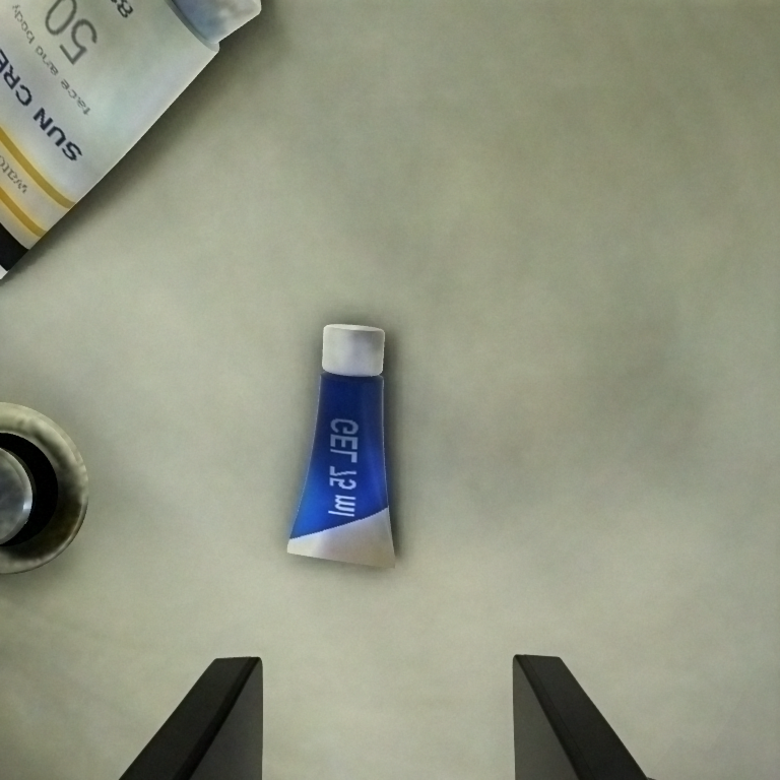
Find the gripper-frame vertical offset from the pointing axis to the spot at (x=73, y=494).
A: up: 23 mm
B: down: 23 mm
A

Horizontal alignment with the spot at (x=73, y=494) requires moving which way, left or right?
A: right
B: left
B

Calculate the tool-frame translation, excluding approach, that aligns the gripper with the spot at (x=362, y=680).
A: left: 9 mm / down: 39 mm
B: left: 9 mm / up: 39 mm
A

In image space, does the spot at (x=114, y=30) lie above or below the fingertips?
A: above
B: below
A

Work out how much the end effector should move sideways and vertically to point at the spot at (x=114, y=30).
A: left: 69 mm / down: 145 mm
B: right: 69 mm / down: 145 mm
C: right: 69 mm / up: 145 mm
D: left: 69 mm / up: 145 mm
D

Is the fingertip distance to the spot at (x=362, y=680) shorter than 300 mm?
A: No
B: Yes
B

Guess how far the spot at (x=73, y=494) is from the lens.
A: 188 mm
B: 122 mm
A

